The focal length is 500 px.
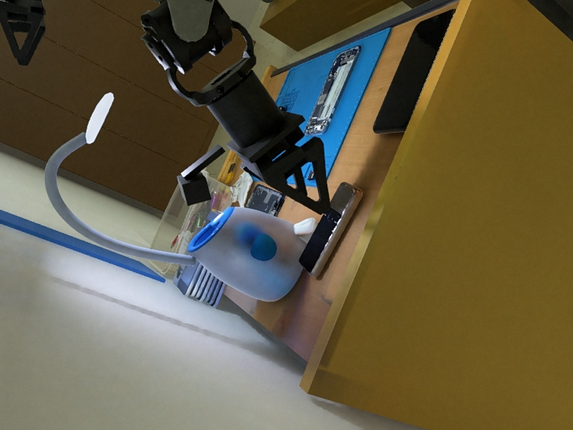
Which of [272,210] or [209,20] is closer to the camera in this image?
[209,20]

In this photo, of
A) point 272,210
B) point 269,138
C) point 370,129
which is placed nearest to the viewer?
point 269,138

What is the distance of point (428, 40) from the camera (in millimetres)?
541

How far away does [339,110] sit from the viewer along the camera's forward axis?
0.677 meters

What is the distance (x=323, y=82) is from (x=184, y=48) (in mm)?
367

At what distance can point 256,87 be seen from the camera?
471mm

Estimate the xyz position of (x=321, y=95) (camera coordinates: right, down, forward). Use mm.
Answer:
(53, -178, 740)

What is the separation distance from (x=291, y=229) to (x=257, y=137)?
0.155 meters

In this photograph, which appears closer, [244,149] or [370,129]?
[244,149]

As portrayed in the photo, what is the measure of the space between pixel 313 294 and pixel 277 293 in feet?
0.200

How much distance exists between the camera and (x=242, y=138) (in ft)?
1.588

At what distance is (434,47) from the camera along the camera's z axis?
525mm

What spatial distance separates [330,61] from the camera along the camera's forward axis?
2.547 ft

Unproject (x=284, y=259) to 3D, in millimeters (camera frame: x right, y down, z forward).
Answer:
(-2, 52, 580)

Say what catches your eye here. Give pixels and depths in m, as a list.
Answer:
- keypad phone (337, 221): 0.544 m
- black smartphone (404, 104): 0.530 m
- off-white cloth (240, 184): 0.880 m

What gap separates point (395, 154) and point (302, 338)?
218 millimetres

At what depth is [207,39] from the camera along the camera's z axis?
44.7 centimetres

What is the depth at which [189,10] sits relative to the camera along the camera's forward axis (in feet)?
1.358
